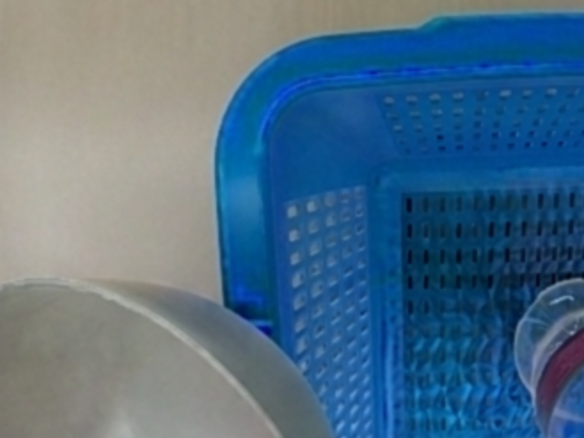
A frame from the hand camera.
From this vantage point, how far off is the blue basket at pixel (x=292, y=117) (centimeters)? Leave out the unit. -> 18.7
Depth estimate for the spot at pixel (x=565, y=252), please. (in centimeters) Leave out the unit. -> 25.9
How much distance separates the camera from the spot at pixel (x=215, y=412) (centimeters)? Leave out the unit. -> 17.0
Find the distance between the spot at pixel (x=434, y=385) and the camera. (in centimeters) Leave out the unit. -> 28.0
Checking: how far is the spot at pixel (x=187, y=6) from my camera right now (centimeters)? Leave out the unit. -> 29.3
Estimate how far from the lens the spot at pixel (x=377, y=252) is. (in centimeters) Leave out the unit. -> 27.8
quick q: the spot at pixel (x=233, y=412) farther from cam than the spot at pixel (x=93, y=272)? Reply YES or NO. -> NO
